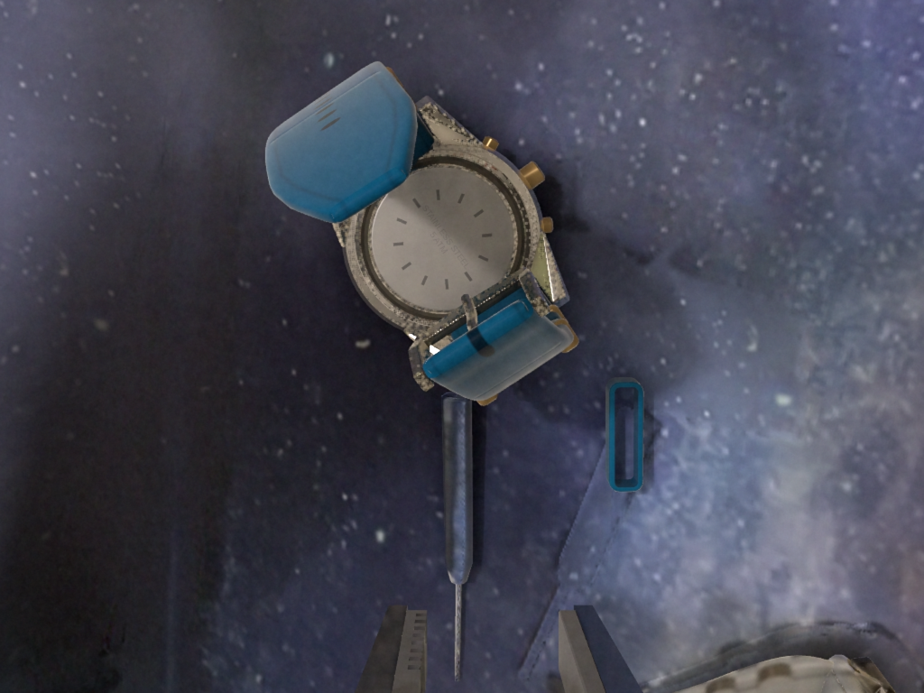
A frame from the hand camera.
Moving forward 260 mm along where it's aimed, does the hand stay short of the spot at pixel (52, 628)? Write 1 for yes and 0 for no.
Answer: 0
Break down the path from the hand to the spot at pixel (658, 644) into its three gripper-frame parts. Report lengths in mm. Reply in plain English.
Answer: Roughly 52 mm to the right, 35 mm down and 103 mm forward.
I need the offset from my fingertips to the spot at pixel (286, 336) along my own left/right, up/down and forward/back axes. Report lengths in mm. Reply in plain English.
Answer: To get to the spot at pixel (286, 336): 54 mm to the left, 55 mm up and 94 mm forward.
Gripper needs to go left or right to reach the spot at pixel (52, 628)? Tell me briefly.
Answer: Left!
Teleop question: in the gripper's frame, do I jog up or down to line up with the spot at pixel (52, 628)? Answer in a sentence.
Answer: To aim directly at the spot at pixel (52, 628), the end effector must shift, in its own frame, down.
